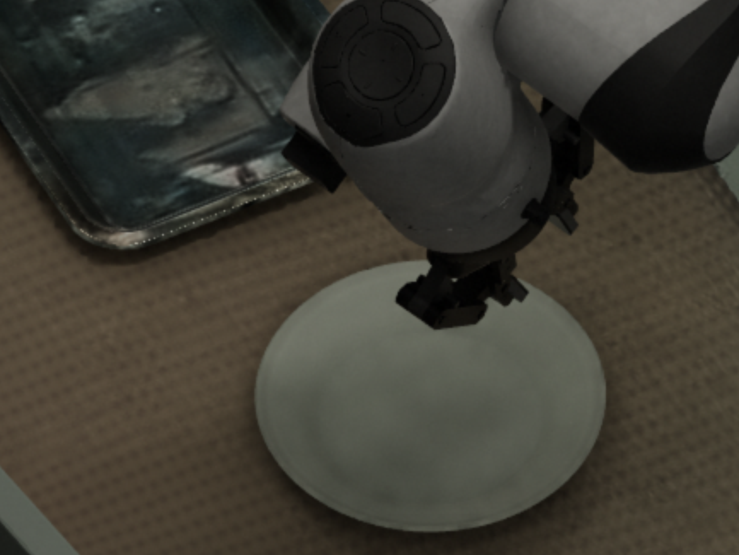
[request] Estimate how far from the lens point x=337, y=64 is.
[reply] About 3.20 m.
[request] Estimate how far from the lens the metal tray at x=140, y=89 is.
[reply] About 3.84 m.
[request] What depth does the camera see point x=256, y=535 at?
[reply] About 3.64 m.
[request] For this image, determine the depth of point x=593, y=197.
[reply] About 3.79 m.
